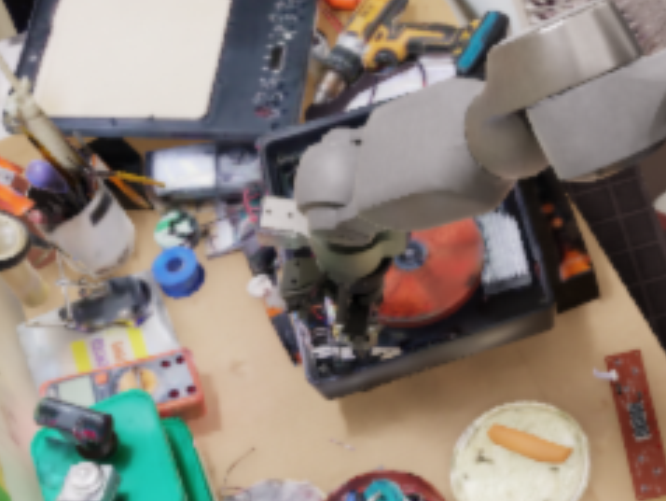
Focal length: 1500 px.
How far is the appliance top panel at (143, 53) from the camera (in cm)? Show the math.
Actual size ≈ 36.9 cm
Edges: (22, 49), (310, 60)
Size in pixels = √((310 - 22)² + (60 - 49)²) = 288 px
Distance from the camera = focal length × actual size / size in pixels = 1500 × 36.9 / 288 = 192.2 cm
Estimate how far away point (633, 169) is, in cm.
210.3
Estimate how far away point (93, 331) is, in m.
1.737
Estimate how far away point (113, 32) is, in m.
1.900
